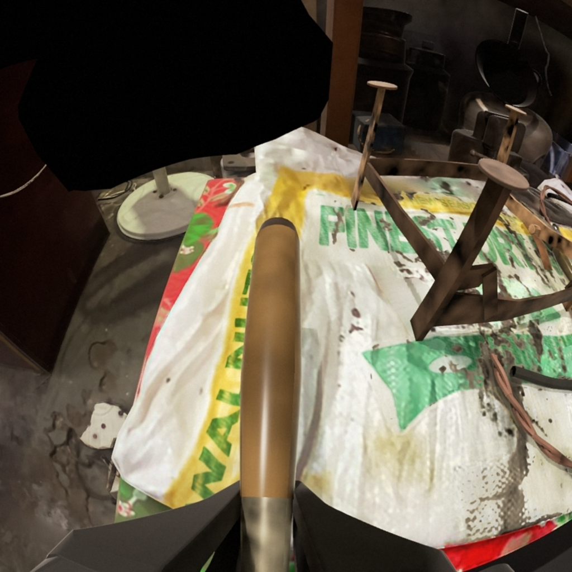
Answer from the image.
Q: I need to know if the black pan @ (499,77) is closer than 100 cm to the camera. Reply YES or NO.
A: YES
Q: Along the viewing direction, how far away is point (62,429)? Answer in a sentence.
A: In camera coordinates, point (62,429) has a depth of 46.5 cm.
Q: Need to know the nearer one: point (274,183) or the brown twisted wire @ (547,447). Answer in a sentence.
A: Between point (274,183) and the brown twisted wire @ (547,447), the one closer to the camera is the brown twisted wire @ (547,447).
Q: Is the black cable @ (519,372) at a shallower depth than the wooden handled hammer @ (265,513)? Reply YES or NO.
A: NO
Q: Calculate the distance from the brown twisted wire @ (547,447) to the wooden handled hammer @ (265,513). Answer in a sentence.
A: The vector from the brown twisted wire @ (547,447) to the wooden handled hammer @ (265,513) has a length of 21.4 cm.
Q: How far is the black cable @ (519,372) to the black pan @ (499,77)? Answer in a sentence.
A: Taking depth into account, the black cable @ (519,372) and the black pan @ (499,77) are 78.9 cm apart.
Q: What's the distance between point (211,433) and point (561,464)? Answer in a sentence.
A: The straight-line distance between point (211,433) and point (561,464) is 25.9 cm.
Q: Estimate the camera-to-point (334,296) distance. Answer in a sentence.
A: The distance from the camera to point (334,296) is 24.6 cm.
